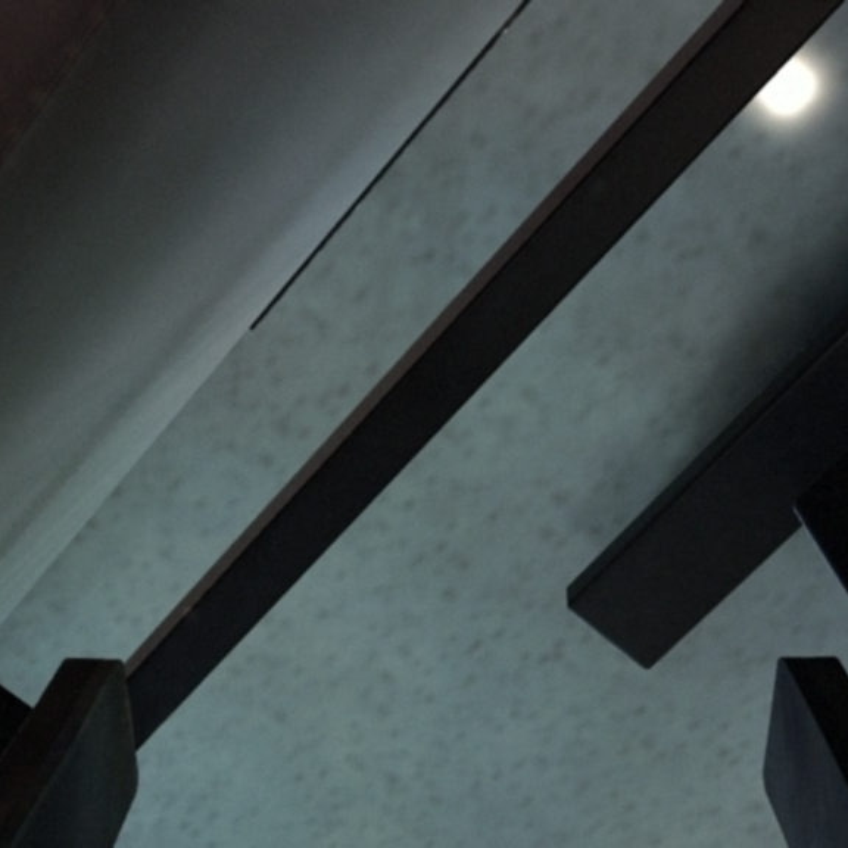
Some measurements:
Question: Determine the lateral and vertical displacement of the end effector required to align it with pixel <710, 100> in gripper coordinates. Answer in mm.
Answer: right 32 / up 77

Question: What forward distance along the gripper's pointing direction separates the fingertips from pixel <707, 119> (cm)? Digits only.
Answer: 0.5

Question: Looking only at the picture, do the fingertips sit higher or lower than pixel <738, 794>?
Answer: Higher.

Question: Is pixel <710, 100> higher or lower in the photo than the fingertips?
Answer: Higher.

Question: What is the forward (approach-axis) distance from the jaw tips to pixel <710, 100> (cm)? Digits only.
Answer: 0.5

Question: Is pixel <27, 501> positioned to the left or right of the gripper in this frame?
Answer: left

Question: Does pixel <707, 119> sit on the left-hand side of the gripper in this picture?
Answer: No.

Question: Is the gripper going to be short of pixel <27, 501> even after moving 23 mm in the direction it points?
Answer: No.

